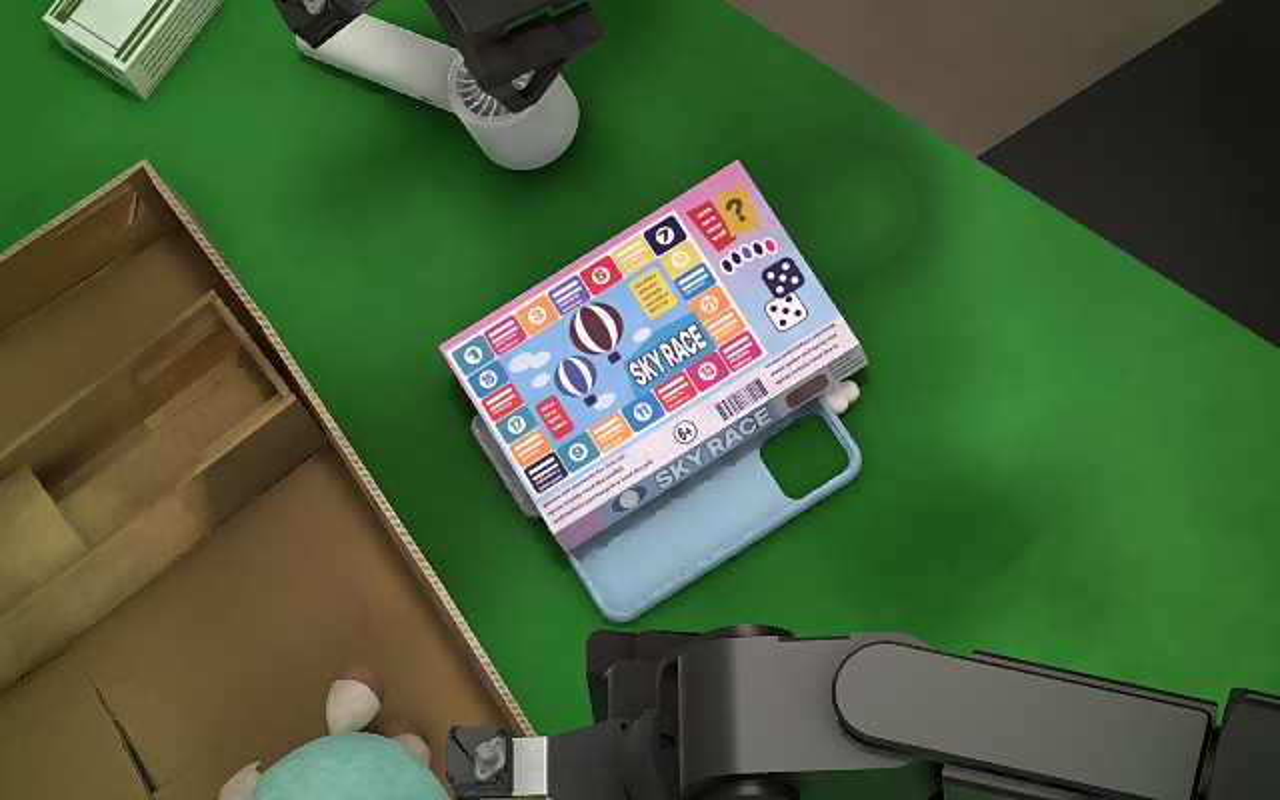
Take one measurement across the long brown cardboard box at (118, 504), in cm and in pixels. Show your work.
True size ≈ 9.9 cm
Opposite edges: (49, 414), (166, 567)
Apparent size = √((166 − 49)² + (567 − 414)²) = 193 px
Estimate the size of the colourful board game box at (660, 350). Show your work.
True size ≈ 17.7 cm
Opposite edges: (501, 449), (805, 260)
Apparent size = √((805 − 501)² + (449 − 260)²) = 358 px
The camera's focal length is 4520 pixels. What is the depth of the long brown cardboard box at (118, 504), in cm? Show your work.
Depth = focal length × true size ÷ apparent size = 4520 × 9.9 ÷ 193 = 231.9 cm
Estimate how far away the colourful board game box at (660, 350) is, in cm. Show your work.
Depth = focal length × true size ÷ apparent size = 4520 × 17.7 ÷ 358 = 223.5 cm
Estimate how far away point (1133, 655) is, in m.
2.187
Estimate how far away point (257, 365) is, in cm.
229.5
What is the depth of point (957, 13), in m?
3.210
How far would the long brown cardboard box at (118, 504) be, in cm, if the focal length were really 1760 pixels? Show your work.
Depth = focal length × true size ÷ apparent size = 1760 × 9.9 ÷ 193 = 90.3 cm
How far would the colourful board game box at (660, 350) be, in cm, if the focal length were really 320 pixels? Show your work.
Depth = focal length × true size ÷ apparent size = 320 × 17.7 ÷ 358 = 15.8 cm
